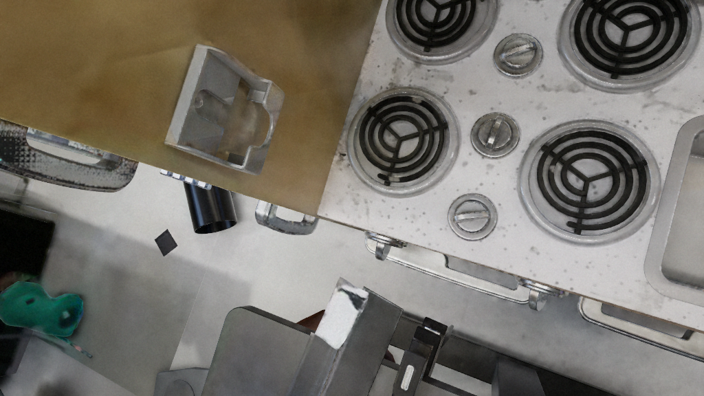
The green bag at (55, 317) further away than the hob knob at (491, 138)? yes
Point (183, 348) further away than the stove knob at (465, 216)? yes
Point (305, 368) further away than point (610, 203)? no
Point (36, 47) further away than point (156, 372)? no
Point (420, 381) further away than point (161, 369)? no
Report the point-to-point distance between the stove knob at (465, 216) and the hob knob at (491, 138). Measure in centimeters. about 8.9 centimetres
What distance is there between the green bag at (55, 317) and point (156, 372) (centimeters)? about 32.7 centimetres
